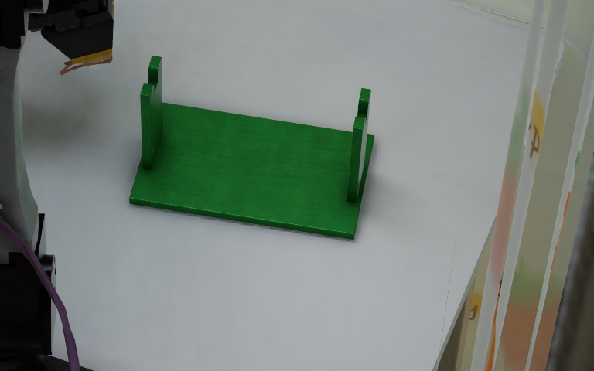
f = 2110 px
Question: Give me the depth of the spot at pixel (56, 366).
Answer: ~159 centimetres

Question: From this vantage point, how far off is the spot at pixel (469, 178)?
Answer: ~177 centimetres

Question: What depth would a depth sensor at the camera report for the spot at pixel (425, 34)?
Answer: ~187 centimetres

Question: How far into the scene is the spot at pixel (136, 124), counting from the camera?
Answer: ~179 centimetres

Question: Roughly how far is the spot at pixel (125, 295) from the spot at pixel (56, 366) in the actual scene?
Answer: ~11 centimetres

Question: If you measured straight from the spot at pixel (425, 34) to the spot at pixel (248, 105) with a ruler, what would you get?
Answer: ~18 centimetres

